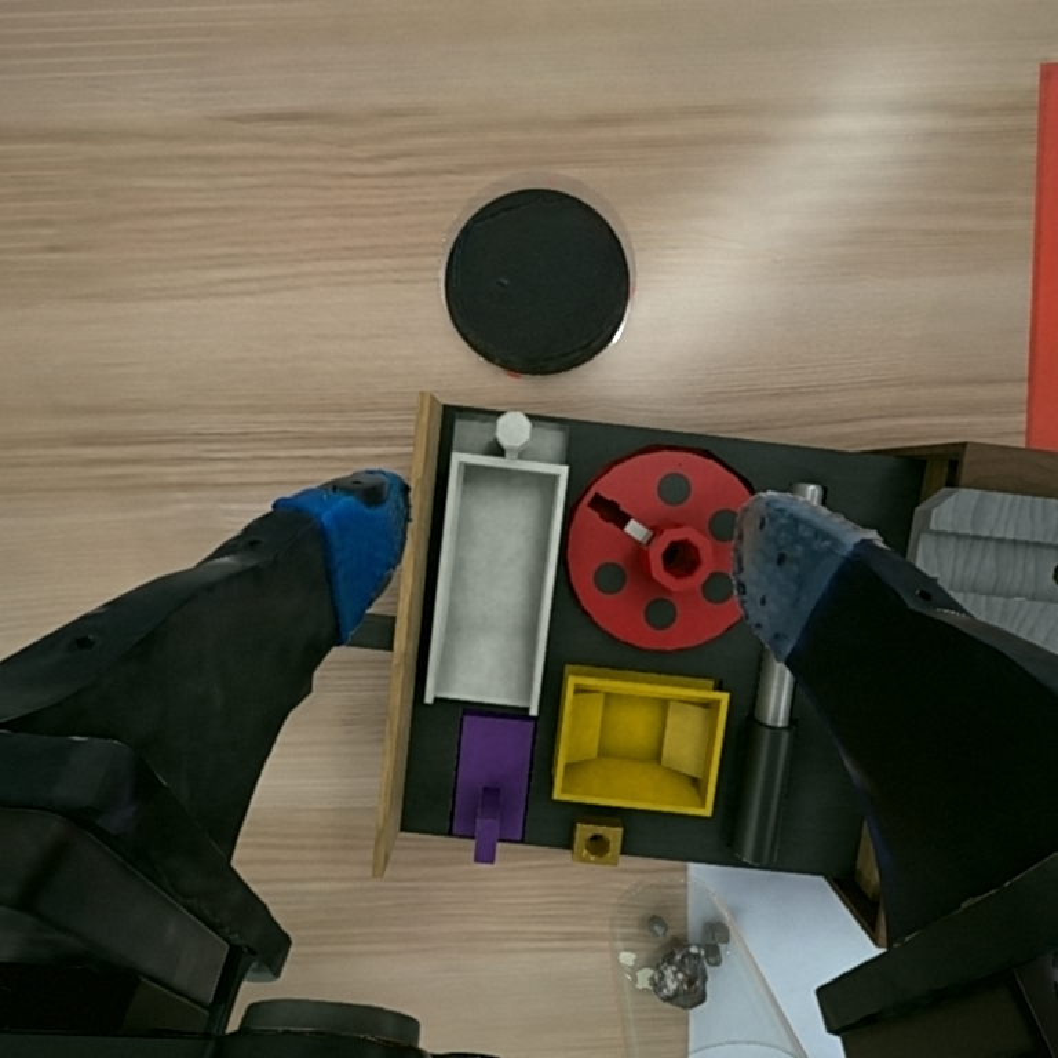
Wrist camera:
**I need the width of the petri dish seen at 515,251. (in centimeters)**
9.1cm

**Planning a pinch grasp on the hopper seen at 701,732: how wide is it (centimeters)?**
6.1cm

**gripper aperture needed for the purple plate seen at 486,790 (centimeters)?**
2.8cm

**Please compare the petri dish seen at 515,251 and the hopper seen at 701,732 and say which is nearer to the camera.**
The hopper

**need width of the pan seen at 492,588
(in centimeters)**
4.1cm

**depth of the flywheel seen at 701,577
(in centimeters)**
19.3cm

